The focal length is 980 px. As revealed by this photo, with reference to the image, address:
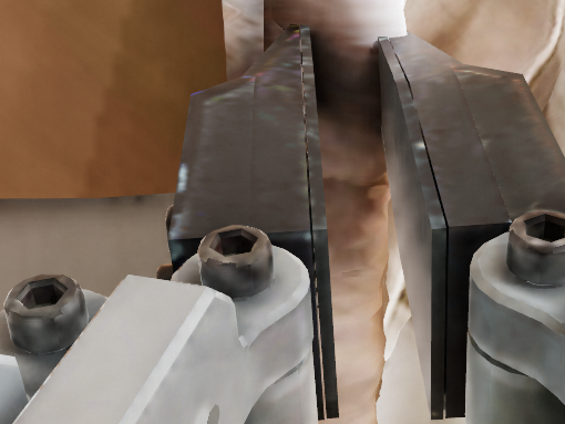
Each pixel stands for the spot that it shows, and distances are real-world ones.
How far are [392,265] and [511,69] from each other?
4.4cm

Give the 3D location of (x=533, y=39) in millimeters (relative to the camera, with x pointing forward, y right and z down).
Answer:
(180, 46, -32)

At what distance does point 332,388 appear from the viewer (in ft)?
0.279

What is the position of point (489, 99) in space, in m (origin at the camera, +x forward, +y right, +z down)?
(0.093, 0.019, -0.011)

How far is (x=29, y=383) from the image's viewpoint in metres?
0.062

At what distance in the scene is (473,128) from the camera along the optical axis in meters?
0.088

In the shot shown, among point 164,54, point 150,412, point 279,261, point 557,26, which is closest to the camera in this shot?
point 150,412

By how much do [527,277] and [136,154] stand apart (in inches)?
6.05

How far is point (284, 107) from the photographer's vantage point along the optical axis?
0.094 metres

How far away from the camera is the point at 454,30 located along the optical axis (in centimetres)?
17.7

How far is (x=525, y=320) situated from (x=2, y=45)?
0.511 feet

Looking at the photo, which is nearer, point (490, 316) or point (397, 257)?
point (490, 316)

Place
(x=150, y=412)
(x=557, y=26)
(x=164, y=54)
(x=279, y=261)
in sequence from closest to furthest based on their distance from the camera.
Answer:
(x=150, y=412) → (x=279, y=261) → (x=557, y=26) → (x=164, y=54)

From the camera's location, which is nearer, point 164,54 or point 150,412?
point 150,412

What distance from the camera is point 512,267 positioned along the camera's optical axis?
0.067 m

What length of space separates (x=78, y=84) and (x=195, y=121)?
11.7 cm

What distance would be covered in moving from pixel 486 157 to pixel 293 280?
2.4cm

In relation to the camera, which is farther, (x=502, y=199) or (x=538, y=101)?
(x=538, y=101)

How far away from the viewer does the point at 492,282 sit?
0.220ft

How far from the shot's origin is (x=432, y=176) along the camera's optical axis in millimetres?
82

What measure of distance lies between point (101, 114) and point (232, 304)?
153 mm

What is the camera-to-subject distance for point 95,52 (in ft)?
0.663

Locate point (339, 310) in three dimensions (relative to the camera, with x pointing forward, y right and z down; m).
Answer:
(0.149, 0.009, 0.015)
